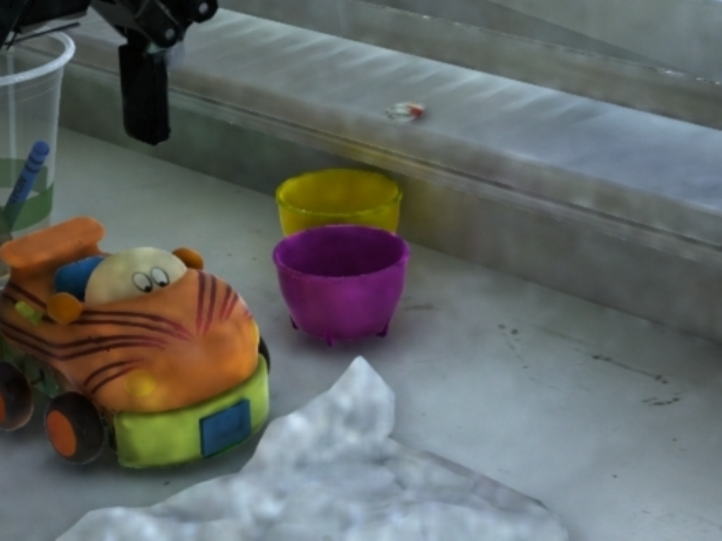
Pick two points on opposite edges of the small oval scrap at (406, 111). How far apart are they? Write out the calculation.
Real size: about 1.7 cm
Opposite edges: (386, 111), (422, 111)
Size in the image = 422 - 386 = 36 px
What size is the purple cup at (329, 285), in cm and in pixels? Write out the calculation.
Real size: about 5.4 cm
Opposite edges: (281, 294), (405, 271)
Size in the image = sqrt((405 - 281)^2 + (294 - 271)^2) = 126 px
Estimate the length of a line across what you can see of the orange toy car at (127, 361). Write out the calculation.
Real size: about 8.2 cm
Opposite edges: (112, 451), (148, 247)
Size in the image = sqrt((148 - 112)^2 + (451 - 247)^2) = 207 px
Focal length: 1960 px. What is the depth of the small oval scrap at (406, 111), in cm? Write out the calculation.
Distance from the camera = focal length * real size / size in the image = 1960 * 1.7 / 36 = 92.6 cm
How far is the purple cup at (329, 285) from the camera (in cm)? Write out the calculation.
Distance from the camera = focal length * real size / size in the image = 1960 * 5.4 / 126 = 84.0 cm
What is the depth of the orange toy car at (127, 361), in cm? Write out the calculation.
Distance from the camera = focal length * real size / size in the image = 1960 * 8.2 / 207 = 77.6 cm
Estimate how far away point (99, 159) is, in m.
1.064
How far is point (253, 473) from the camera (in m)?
0.728
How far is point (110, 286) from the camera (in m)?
0.754
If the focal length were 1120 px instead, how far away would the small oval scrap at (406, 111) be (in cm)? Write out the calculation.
Distance from the camera = focal length * real size / size in the image = 1120 * 1.7 / 36 = 52.9 cm
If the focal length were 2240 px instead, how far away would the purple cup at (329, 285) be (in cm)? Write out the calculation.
Distance from the camera = focal length * real size / size in the image = 2240 * 5.4 / 126 = 96.0 cm
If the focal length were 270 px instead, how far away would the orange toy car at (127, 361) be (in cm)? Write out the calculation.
Distance from the camera = focal length * real size / size in the image = 270 * 8.2 / 207 = 10.7 cm
